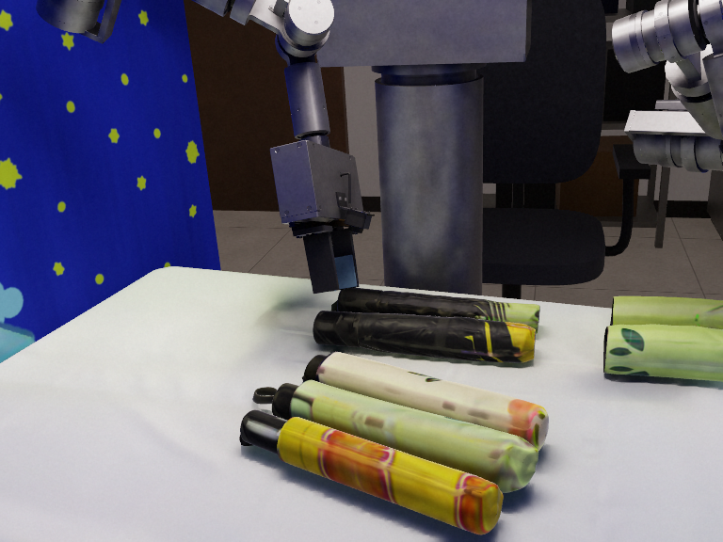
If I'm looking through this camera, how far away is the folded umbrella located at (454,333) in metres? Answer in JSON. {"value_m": 0.860}
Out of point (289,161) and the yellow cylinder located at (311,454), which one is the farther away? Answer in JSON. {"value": "point (289,161)"}
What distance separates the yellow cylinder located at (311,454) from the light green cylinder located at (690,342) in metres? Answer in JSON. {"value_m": 0.418}
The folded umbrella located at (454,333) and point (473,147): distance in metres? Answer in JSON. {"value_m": 0.326}
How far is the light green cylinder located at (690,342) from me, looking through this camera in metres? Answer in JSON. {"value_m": 0.783}
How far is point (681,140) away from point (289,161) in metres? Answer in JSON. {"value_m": 0.458}
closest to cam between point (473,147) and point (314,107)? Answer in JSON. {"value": "point (314,107)"}
